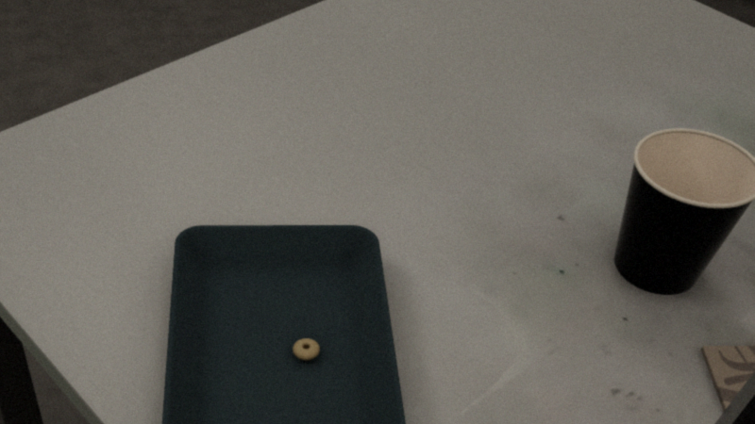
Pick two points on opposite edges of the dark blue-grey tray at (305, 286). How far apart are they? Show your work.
Physical span ≈ 15.0 cm
Edges: (167, 353), (395, 353)
Apparent span = 395 − 167 = 228 px
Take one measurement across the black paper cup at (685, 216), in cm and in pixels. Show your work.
Physical span ≈ 12.2 cm
Edges: (671, 294), (702, 130)
Apparent span = √((702 − 671)² + (294 − 130)²) = 167 px
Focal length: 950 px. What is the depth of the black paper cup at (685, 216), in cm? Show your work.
Depth = focal length × physical span ÷ apparent span = 950 × 12.2 ÷ 167 = 69.4 cm
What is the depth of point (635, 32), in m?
0.977
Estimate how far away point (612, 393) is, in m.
0.649
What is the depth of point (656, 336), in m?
0.686
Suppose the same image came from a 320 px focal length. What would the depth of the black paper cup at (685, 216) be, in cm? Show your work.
Depth = focal length × physical span ÷ apparent span = 320 × 12.2 ÷ 167 = 23.4 cm
